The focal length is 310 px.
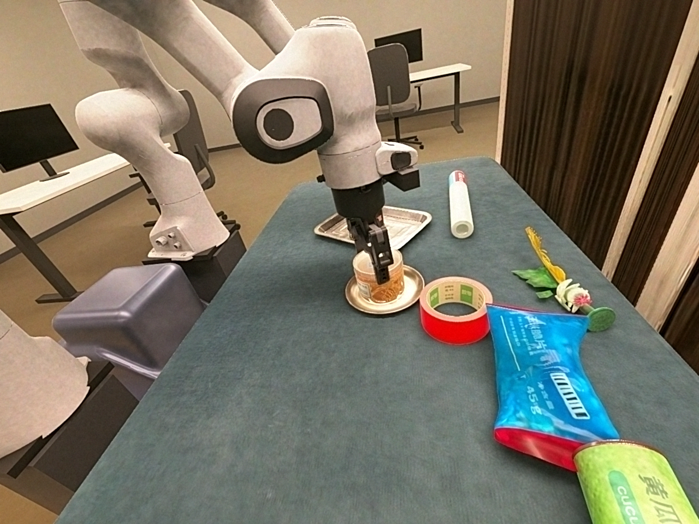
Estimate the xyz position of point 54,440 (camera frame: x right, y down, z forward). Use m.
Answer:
(-0.411, 0.249, 0.432)

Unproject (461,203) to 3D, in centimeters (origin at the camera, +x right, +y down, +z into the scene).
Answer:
(25.3, -13.2, 69.7)

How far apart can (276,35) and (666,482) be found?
0.824 metres

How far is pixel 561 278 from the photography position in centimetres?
46.9

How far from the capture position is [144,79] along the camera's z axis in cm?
65.9

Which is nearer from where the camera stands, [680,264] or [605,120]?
[680,264]

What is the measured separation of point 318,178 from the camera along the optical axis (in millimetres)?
425

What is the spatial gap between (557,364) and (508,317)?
2.83 inches

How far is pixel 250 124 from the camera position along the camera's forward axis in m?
0.327

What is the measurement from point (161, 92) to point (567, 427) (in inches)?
35.96

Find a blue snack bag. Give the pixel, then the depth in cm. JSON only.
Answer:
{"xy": [540, 395], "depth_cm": 32.0}

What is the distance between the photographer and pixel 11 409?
1.321 ft

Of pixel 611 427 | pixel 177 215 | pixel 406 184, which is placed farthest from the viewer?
pixel 177 215

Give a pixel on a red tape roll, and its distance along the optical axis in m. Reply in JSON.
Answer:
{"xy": [461, 291], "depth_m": 0.489}

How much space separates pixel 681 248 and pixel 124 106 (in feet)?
3.435

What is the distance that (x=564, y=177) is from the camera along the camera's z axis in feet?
3.582

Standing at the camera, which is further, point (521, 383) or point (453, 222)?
point (453, 222)

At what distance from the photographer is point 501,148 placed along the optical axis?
1286mm

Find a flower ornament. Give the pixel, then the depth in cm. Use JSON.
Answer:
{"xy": [597, 319], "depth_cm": 40.1}

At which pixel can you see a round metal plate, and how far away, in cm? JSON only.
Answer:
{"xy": [413, 286], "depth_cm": 55.3}

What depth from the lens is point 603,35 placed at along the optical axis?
0.850 meters

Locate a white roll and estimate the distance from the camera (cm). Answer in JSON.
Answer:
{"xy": [456, 181], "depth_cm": 80.5}
